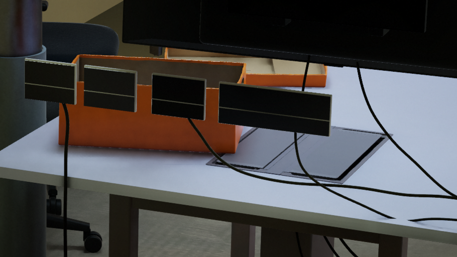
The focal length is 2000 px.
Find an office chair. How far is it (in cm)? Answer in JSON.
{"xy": [93, 246], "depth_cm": 587.4}
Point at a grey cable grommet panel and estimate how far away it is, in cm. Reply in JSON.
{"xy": [284, 161], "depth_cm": 438.2}
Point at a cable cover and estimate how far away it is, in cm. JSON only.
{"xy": [318, 161], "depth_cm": 438.6}
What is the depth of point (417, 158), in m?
4.444
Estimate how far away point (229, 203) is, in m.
4.125
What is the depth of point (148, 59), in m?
4.622
